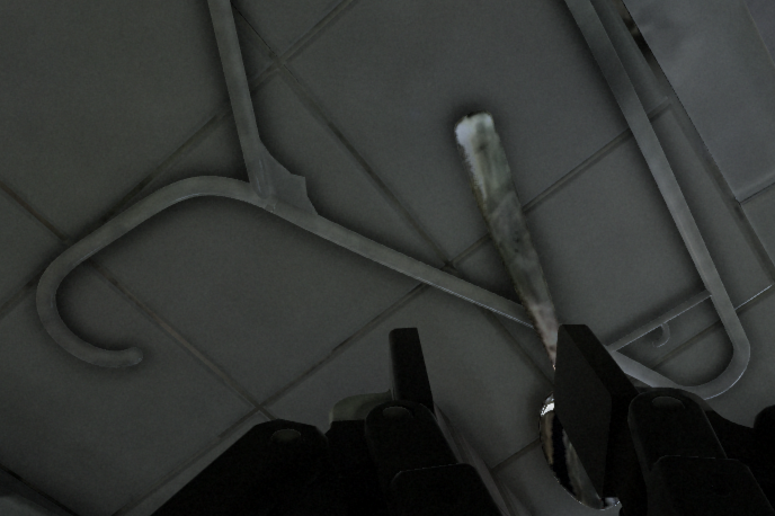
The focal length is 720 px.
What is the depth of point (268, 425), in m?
0.12
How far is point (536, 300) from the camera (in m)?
0.31
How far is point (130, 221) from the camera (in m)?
0.28
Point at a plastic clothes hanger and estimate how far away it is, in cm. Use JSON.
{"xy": [268, 193], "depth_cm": 28.4}
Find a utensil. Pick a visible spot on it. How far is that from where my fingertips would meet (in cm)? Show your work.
Where the fingertips would meet: at (485, 363), depth ≈ 16.8 cm
Utensil: at (520, 255), depth ≈ 30.6 cm
Forward = object depth − fingertip depth = 30.6 − 16.8 = 13.8 cm
Right of the fingertips ≈ 3.7 cm
Down from the fingertips ≈ -3.1 cm
Total distance = √(forward² + right² + down²) = √(13.8² + 3.7² + (-3.1)²) = 14.6 cm
